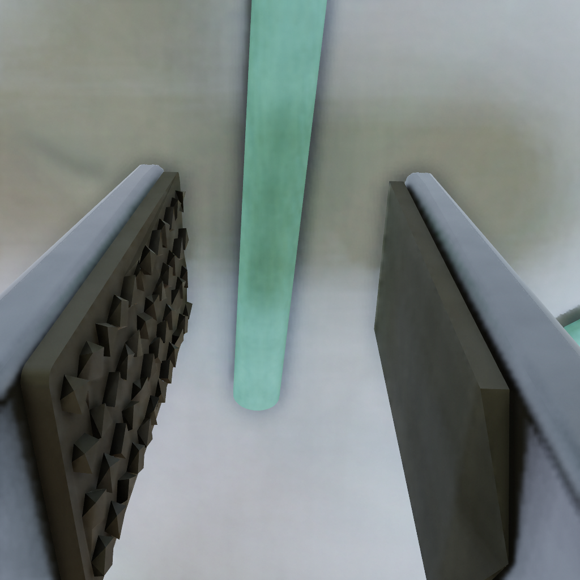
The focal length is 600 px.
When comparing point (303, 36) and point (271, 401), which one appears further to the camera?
point (271, 401)

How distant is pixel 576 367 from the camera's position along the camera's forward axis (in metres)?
0.042

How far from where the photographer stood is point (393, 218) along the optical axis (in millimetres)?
79

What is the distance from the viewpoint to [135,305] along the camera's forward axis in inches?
2.49

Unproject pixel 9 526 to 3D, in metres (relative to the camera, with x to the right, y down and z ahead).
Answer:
(-0.019, 0.016, 0.040)

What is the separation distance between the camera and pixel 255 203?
0.316ft

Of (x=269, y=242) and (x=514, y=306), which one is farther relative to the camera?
(x=269, y=242)

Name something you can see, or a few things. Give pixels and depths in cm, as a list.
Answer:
- green chalk stick [263, 319]: 10.6 cm

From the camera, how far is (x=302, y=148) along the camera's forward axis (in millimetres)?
93

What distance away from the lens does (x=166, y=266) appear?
0.075 m

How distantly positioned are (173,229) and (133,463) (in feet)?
0.097

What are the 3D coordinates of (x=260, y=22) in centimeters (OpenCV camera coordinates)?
(-0.4, -3.7, 8.4)

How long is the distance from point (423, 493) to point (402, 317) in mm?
21

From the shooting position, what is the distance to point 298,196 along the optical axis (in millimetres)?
97

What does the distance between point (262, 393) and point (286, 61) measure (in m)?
0.059

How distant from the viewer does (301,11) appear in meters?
0.082

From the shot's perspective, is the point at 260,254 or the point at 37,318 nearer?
the point at 37,318
